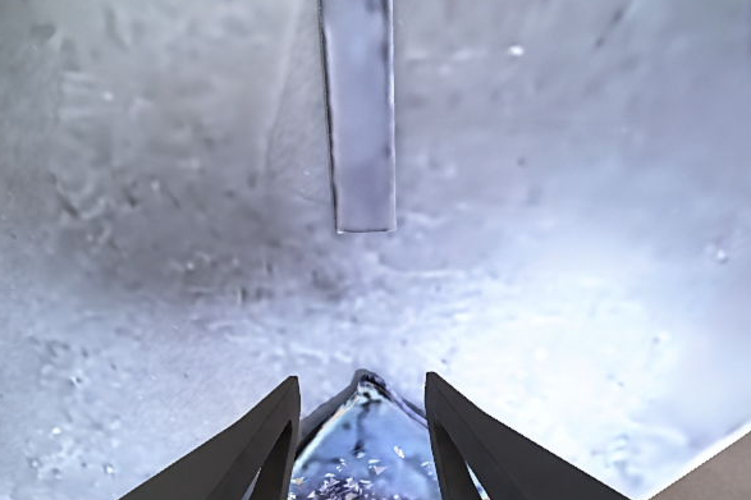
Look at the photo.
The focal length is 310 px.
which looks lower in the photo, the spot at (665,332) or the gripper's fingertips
The gripper's fingertips are lower in the photo.
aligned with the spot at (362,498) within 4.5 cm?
nope
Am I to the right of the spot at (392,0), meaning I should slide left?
nope
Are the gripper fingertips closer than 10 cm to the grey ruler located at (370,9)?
nope
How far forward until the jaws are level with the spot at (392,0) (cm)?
Roughly 6.1 cm ahead of the tips.
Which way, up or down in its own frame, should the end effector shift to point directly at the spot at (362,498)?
The gripper should go down.
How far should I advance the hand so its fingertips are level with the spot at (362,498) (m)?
0.022 m or so.
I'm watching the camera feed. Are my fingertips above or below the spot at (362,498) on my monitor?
The fingertips appear above the spot at (362,498) in the photo.
